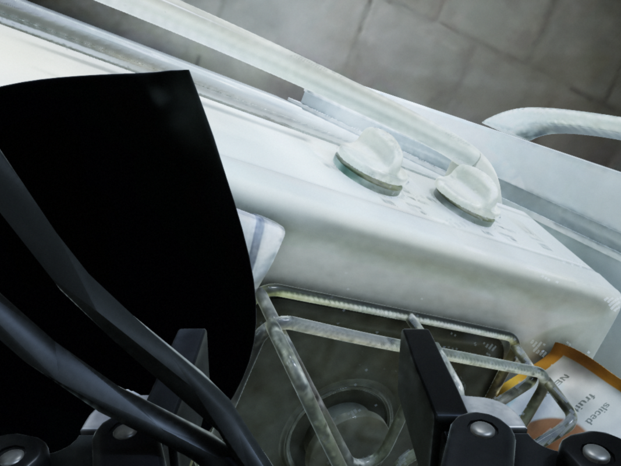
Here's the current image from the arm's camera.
Operator: Depth to the stove grate near (320,329), please. Round it. Use a full sentence.
Robot: The estimated depth of the stove grate near (320,329) from the camera is 28 centimeters.
Operator: From this vantage point, how far off is the burner knob near (472,185)? Round it. Use a full sentence.
Robot: The range from the camera to the burner knob near (472,185) is 40 centimeters.
Operator: If I'm looking through this camera, how far away is the white oven door handle near (404,119)? Round it. Use a full sentence.
Robot: The depth at the white oven door handle near (404,119) is 44 centimeters.
Operator: Tell me the distance between the camera and the point at (469,53). Round it. Use a full sentence.
Robot: The depth of the point at (469,53) is 133 centimeters.
